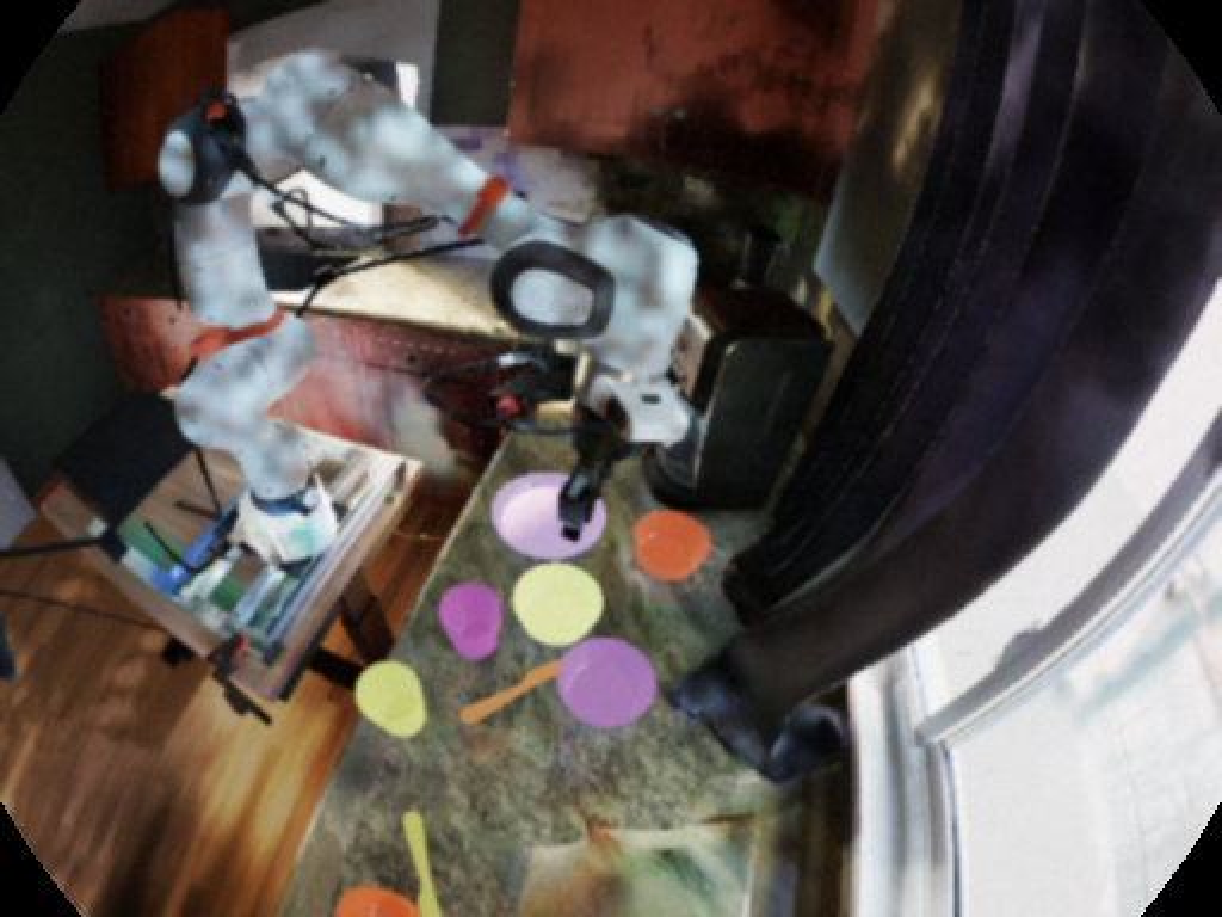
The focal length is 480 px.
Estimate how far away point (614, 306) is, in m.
0.394
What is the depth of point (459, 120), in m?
1.415
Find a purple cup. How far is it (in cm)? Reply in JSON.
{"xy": [478, 610], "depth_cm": 59.9}
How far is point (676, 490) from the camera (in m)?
0.837
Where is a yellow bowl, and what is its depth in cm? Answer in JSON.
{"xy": [562, 602], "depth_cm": 66.4}
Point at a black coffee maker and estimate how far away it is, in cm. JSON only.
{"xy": [779, 352], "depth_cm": 64.3}
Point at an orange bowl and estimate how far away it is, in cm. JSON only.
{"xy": [676, 543], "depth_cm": 78.1}
